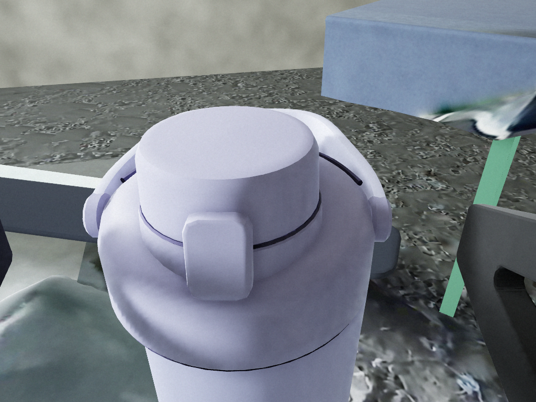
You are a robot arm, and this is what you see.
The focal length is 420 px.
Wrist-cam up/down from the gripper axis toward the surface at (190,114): up
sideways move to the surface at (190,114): 1.0cm left
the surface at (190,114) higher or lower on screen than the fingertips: higher
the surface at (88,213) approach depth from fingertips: 1.2cm
